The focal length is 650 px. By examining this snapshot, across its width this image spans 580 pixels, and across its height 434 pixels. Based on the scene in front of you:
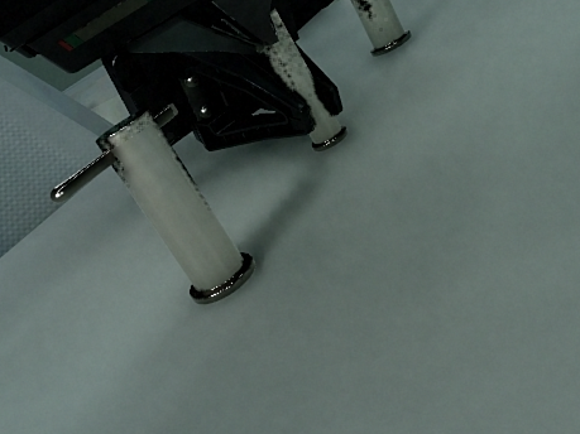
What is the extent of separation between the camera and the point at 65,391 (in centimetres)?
21.2

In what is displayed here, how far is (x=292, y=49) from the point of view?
0.28 m

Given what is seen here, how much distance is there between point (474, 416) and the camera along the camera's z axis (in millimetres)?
120

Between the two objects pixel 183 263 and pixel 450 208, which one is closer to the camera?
pixel 450 208

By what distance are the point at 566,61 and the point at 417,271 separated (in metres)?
0.12

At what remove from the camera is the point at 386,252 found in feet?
0.61

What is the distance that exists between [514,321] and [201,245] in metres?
0.10

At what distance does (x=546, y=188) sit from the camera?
0.17 m

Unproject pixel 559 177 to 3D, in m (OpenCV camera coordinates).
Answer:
(0.069, -0.010, 0.176)

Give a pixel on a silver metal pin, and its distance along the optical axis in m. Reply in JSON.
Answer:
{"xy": [202, 232], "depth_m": 0.208}

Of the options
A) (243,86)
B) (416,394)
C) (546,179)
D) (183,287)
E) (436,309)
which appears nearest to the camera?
(416,394)

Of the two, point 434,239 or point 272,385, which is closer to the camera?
point 272,385

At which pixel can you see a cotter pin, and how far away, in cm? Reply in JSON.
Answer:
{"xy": [109, 159], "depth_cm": 19.6}

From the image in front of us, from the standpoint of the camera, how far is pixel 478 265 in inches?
6.28

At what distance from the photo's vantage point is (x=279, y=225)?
244 mm

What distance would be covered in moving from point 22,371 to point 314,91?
16.9 cm

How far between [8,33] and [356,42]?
0.33 meters

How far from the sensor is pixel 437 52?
33.6 cm

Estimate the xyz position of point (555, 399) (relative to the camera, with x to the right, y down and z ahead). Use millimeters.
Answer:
(45, 31, 115)
